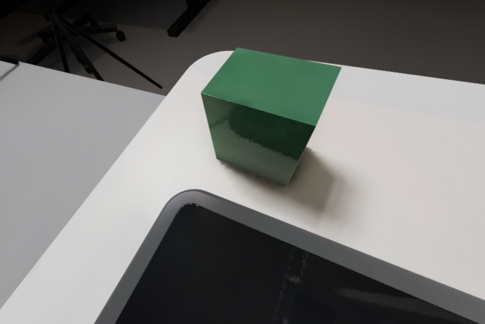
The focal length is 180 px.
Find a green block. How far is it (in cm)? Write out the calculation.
Position in the image: (264, 102)
Edges: (208, 82), (314, 128)
Apparent size = √((314 − 208)² + (128 − 82)²) = 116 px
True size ≈ 3.6 cm
Depth = focal length × true size / apparent size = 180 × 3.6 / 116 = 5.6 cm
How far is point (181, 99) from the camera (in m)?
0.11
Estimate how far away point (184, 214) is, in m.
0.08
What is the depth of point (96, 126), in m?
0.28
